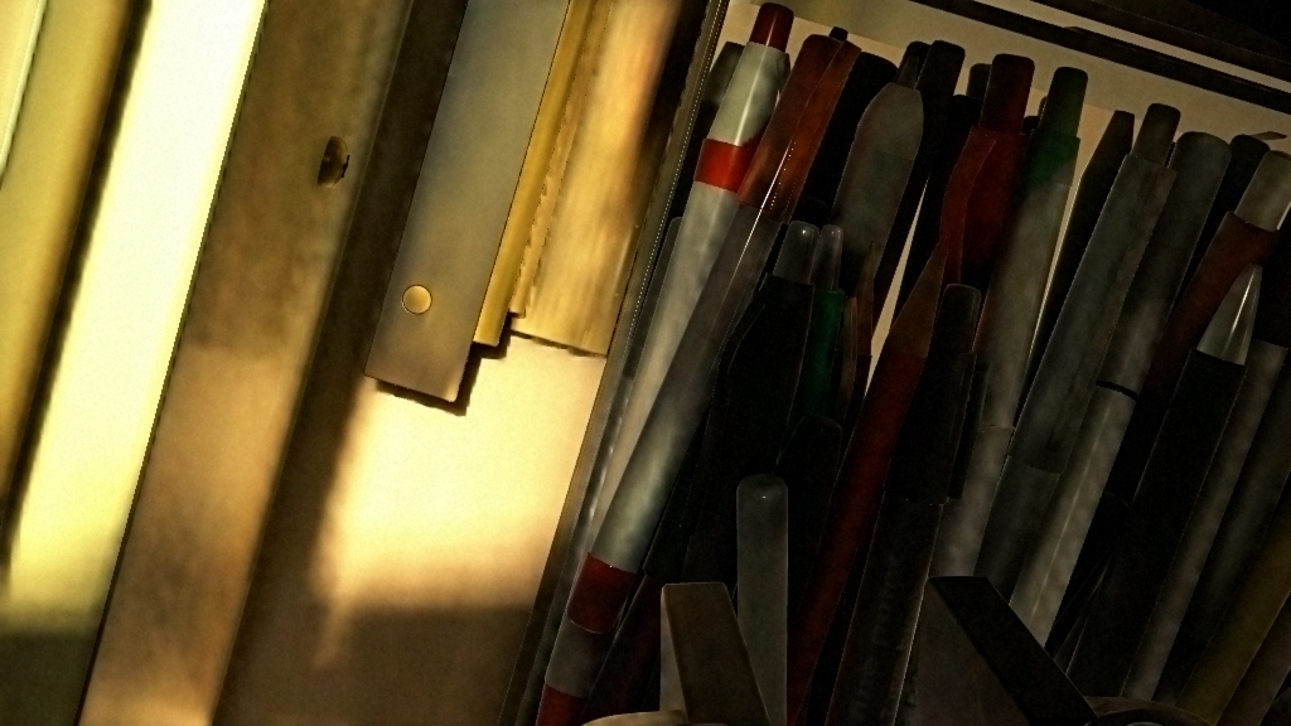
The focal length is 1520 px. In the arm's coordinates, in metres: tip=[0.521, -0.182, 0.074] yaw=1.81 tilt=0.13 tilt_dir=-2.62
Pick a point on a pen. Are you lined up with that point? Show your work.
Pen: at (1034, 449)
Going straight down, the gripper lands at: (730, 496)
Error right in the image ≈ 0.056 m
Error up in the image ≈ 0.006 m
Image right, in the arm's axes = (cos(yaw), sin(yaw)) = (cos(1.81), sin(1.81)) = (-0.237, 0.972)
Image up, in the arm's axes = (-sin(yaw), cos(yaw)) = (-0.972, -0.237)
Move = error right × image right + error up × image up = 0.056 × (-0.237, 0.972) + 0.006 × (-0.972, -0.237) = (-0.019, 0.053) m
New position = tip + move = (0.521, -0.182) + (-0.019, 0.053) = (0.502, -0.129) m
Distance to move = √((-0.019)² + 0.053²) = 0.056 m
Lined up (within 0.02 m)? 0.056 ≥ 0.02, so no
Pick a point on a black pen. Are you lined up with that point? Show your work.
Black pen: at (1169, 474)
Going straight down, the gripper lands at: (730, 496)
Error right in the image ≈ 0.079 m
Error up in the image ≈ 0.002 m
Image right, in the arm's axes = (cos(yaw), sin(yaw)) = (cos(1.81), sin(1.81)) = (-0.237, 0.972)
Image up, in the arm's axes = (-sin(yaw), cos(yaw)) = (-0.972, -0.237)
Move = error right × image right + error up × image up = 0.079 × (-0.237, 0.972) + 0.002 × (-0.972, -0.237) = (-0.021, 0.076) m
New position = tip + move = (0.521, -0.182) + (-0.021, 0.076) = (0.500, -0.106) m
Distance to move = √((-0.021)² + 0.076²) = 0.079 m
Lined up (within 0.02 m)? 0.079 ≥ 0.02, so no
